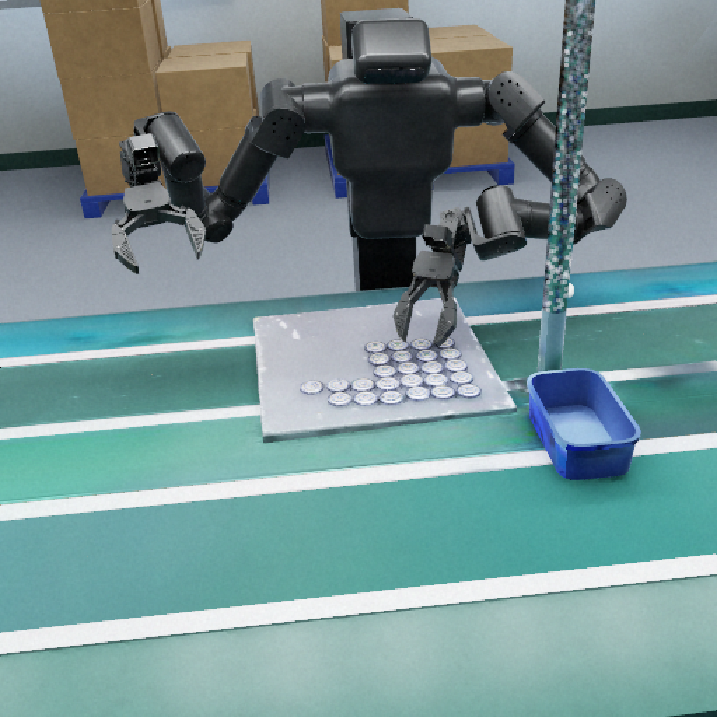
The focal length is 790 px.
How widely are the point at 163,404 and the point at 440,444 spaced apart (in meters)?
0.55

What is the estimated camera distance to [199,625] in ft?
3.43

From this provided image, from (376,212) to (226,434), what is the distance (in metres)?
0.63

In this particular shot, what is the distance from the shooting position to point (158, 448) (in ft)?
4.56

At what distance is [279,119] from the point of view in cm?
157.9

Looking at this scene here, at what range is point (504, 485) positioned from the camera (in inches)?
49.62

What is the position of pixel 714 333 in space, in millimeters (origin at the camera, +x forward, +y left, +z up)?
(1641, -742, 51)

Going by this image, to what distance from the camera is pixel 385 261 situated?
2.00m

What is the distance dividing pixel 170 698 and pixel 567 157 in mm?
961

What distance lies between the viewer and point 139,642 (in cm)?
103.2

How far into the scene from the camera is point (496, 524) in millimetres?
1184

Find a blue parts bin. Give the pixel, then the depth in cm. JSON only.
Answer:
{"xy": [600, 447], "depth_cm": 121.5}

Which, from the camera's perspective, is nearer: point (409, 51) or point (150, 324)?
point (409, 51)

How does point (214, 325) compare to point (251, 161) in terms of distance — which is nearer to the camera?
point (251, 161)

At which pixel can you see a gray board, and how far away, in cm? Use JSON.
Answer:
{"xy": [280, 350], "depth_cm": 164.9}

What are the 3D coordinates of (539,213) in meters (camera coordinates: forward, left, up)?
(1.566, -0.360, 0.288)

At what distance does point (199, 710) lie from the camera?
3.084ft

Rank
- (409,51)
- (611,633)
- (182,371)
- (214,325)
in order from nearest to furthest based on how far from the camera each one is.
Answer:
(611,633)
(409,51)
(182,371)
(214,325)

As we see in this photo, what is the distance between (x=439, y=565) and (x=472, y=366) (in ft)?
1.76

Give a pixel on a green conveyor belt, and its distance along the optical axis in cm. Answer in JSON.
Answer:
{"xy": [123, 383], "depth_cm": 159.1}
